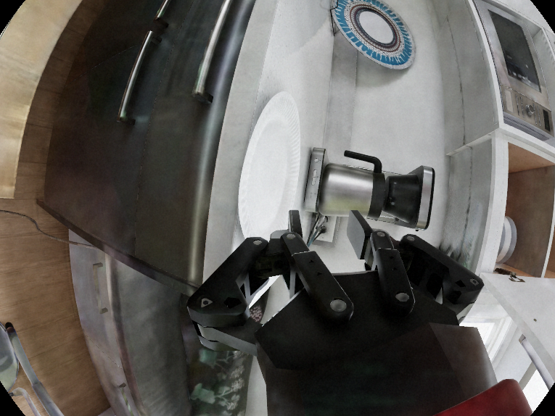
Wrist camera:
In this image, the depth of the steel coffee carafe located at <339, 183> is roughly 564 mm.
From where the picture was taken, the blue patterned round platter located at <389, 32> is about 672 mm away.
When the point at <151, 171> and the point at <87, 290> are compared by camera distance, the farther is the point at <87, 290>.
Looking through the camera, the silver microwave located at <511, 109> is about 327 mm away.
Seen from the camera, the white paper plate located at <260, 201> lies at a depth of 278 mm.
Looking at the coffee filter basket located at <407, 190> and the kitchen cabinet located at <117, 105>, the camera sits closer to the kitchen cabinet.
